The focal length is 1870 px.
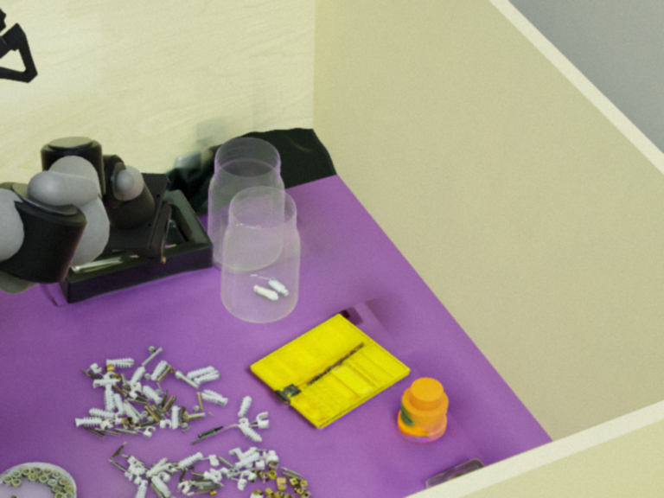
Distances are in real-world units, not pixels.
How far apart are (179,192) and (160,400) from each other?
33.7cm

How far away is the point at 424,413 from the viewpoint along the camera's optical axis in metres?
2.061

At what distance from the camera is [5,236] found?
1630mm

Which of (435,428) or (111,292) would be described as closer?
(435,428)

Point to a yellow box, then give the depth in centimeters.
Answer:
(355, 363), 216.1 centimeters

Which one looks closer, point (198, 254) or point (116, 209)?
point (116, 209)

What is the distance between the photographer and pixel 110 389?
2117mm

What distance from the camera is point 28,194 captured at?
1.668m

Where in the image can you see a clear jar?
(257, 299)

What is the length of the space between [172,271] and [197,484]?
338 mm

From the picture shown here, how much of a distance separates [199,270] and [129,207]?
0.232 meters

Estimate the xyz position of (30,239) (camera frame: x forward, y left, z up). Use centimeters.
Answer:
(164.3, 26.4, 0.8)

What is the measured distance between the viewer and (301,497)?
2.011 meters

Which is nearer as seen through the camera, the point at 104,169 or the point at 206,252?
the point at 104,169

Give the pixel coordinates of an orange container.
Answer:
[422, 399]

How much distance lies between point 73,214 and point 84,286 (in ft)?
1.826

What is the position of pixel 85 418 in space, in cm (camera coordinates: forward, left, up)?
(208.0, 27.4, -18.9)

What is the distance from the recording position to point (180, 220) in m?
2.320

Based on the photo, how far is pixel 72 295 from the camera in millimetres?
2219

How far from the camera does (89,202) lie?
68.35 inches
